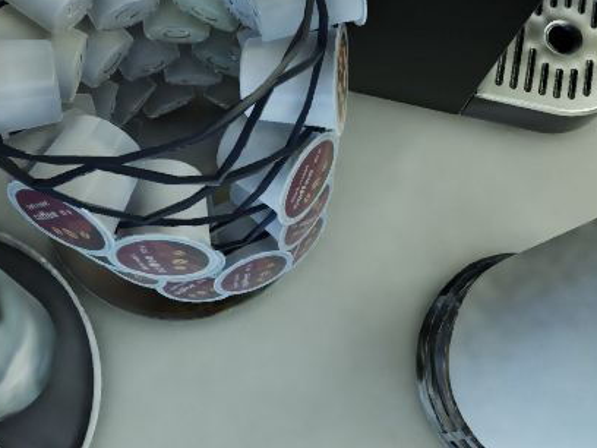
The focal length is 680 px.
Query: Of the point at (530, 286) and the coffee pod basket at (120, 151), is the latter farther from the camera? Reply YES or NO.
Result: NO
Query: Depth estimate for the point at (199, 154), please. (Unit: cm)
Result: 49.9
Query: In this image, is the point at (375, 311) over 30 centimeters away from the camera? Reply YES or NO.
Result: YES
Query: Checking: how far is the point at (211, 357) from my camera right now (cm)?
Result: 48.2
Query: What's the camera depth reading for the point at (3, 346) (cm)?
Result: 36.3
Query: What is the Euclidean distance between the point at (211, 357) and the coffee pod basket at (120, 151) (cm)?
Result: 22.9
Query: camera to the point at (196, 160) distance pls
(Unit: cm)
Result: 49.8
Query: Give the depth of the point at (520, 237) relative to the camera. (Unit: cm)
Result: 51.9
